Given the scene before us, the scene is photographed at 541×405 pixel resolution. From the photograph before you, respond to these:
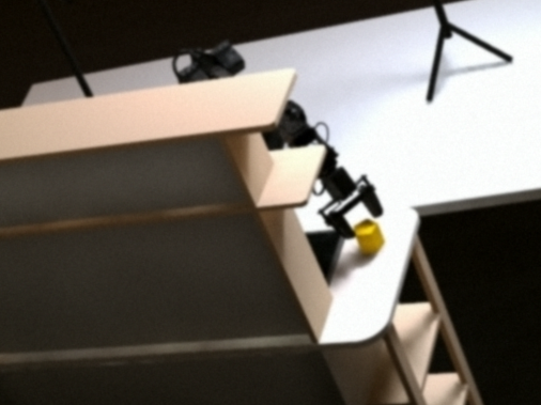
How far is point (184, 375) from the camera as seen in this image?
2.370 meters

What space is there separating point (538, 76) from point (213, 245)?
86.7 centimetres

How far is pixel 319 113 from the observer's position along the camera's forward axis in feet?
9.621

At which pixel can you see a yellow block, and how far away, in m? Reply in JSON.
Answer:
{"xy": [374, 240], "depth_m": 2.350}

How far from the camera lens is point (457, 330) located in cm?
299.7

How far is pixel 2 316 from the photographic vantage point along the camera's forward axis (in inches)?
95.76

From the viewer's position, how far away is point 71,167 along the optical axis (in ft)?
7.079

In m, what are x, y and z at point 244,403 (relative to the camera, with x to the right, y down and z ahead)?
(-0.041, 0.313, 2.377)

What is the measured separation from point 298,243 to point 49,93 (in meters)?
1.310

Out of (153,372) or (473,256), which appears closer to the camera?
(153,372)

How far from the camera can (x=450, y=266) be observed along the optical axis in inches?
124.06

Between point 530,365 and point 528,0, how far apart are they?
0.715 metres

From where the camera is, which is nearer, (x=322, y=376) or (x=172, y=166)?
(x=172, y=166)

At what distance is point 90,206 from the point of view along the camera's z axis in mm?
2201

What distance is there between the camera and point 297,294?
2193 millimetres

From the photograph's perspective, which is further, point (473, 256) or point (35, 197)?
point (473, 256)

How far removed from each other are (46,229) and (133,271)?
0.145m

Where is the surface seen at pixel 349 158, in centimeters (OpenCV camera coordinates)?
(14.4, -8.0, 278.3)
